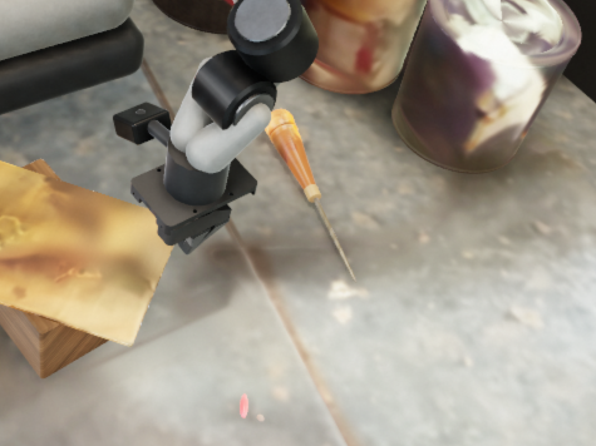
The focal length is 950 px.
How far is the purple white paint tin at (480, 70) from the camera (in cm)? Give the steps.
True size: about 16.5 cm
Opposite edges: (415, 38), (544, 103)
Apparent size = sqrt((544 - 415)^2 + (103 - 38)^2) = 144 px
Distance from the camera = focal length * true size / apparent size = 950 * 16.5 / 144 = 108.9 cm
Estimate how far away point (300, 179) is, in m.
1.103
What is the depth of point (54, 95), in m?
1.081
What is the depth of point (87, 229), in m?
0.927
